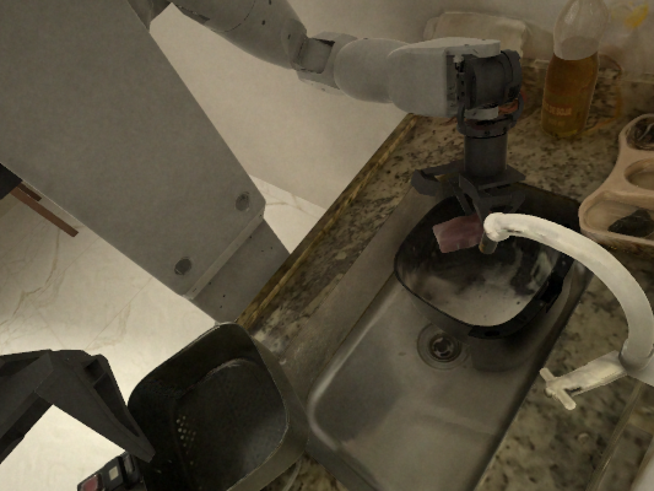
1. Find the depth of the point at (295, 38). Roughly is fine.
roughly 77cm
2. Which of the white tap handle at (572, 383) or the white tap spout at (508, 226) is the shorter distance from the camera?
the white tap spout
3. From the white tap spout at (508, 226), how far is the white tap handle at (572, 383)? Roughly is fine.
roughly 19cm
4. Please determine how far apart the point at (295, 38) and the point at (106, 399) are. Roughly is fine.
roughly 70cm
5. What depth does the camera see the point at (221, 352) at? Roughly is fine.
roughly 64cm
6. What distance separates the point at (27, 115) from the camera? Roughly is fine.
roughly 36cm
